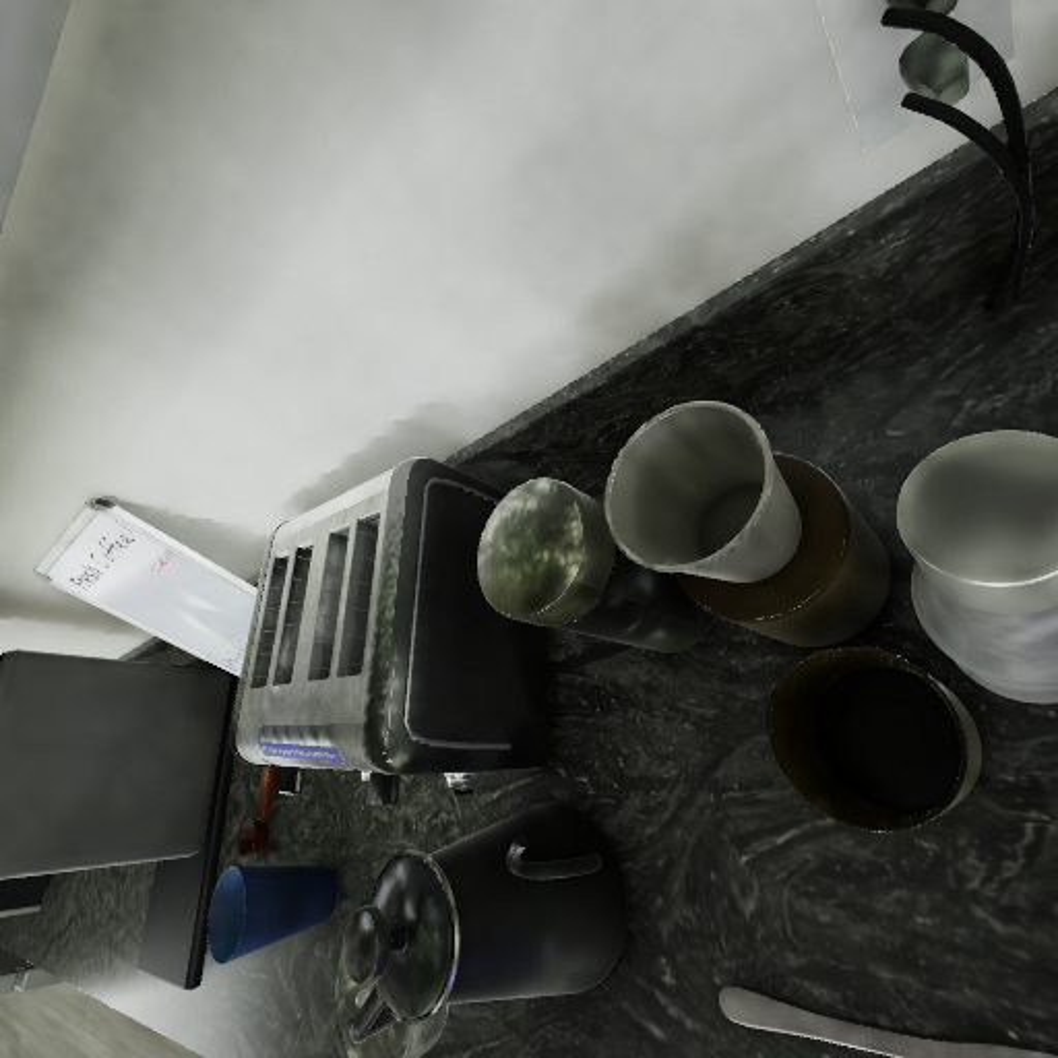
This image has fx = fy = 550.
Of the black gooseneck kettle near [546, 858] and the whiteboard near [168, 606], the one in front from the camera's view is the black gooseneck kettle.
The span of the silver metal cup near [749, 527] from edge to edge is 0.092 m.
Between the silver toaster near [368, 645] and the silver metal cup near [749, 527], the one lying at greater depth is the silver toaster.
